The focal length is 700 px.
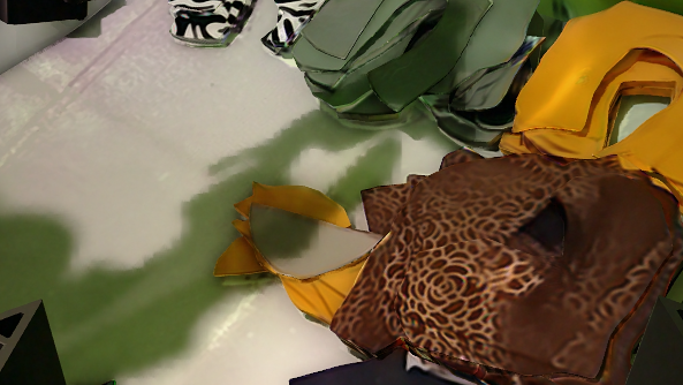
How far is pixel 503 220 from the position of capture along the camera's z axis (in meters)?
0.451

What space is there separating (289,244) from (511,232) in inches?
5.94

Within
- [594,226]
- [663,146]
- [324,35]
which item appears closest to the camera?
[594,226]

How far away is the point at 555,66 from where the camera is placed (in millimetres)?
515

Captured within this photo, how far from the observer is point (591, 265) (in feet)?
1.383

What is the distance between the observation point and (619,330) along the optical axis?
402 millimetres

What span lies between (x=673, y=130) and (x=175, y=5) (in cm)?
43.4

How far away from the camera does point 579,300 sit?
0.412 metres

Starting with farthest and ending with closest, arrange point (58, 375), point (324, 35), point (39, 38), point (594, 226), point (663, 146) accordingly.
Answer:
1. point (39, 38)
2. point (324, 35)
3. point (663, 146)
4. point (594, 226)
5. point (58, 375)

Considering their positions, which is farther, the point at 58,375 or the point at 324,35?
the point at 324,35

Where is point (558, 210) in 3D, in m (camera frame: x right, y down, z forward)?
(0.137, 0.011, 0.445)

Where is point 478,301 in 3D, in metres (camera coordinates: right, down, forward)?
(0.082, 0.065, 0.422)

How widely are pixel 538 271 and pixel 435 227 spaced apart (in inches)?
2.78

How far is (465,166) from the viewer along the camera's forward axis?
49.0cm

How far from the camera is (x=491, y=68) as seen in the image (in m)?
0.526

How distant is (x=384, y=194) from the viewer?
51.6 cm

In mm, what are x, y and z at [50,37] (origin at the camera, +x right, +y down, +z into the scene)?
(-272, -145, 657)

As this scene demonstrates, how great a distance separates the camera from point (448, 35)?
0.543 metres

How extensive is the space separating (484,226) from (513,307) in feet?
0.191

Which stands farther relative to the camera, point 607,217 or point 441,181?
point 441,181

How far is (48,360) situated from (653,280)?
0.379m

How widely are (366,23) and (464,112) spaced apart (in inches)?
4.48
